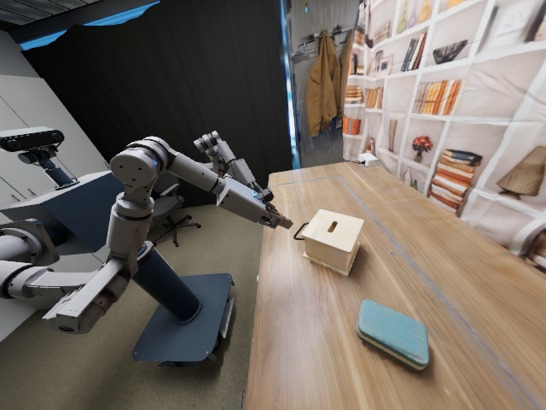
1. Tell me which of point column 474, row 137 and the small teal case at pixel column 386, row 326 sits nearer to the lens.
The small teal case at pixel column 386, row 326.
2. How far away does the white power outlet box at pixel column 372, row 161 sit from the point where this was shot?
103.5 centimetres.
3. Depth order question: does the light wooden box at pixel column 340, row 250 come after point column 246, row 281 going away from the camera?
No.
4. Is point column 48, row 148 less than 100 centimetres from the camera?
Yes.
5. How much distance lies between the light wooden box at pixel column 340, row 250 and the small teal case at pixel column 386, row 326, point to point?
17.3 centimetres.
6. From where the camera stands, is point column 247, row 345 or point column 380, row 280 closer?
Point column 380, row 280.
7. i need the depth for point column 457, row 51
51.9 centimetres.
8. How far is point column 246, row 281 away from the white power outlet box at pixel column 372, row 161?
140.2 centimetres.
